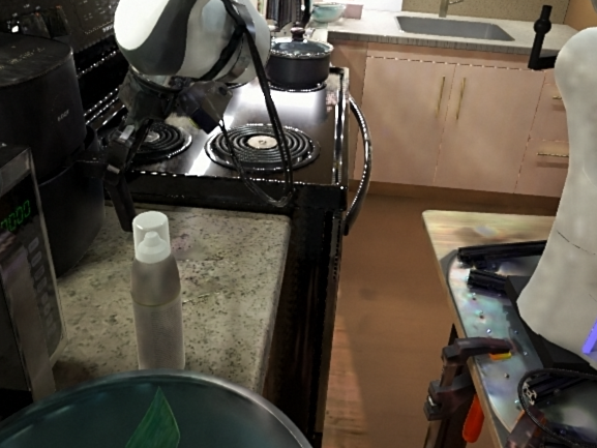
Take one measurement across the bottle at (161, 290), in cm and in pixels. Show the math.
Physical span ~ 5.1 cm
Edge pixels: (130, 292), (180, 289)
Span in the image = sqrt((180 - 130)**2 + (292 - 289)**2) = 50 px
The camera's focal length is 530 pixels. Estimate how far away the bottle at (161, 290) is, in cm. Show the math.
Distance = focal length * physical span / span in the image = 530 * 5.1 / 50 = 54.1 cm
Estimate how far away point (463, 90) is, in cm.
241.9
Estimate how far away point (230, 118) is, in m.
1.207
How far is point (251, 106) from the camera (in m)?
1.287
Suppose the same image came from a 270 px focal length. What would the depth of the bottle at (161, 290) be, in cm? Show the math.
Distance = focal length * physical span / span in the image = 270 * 5.1 / 50 = 27.5 cm
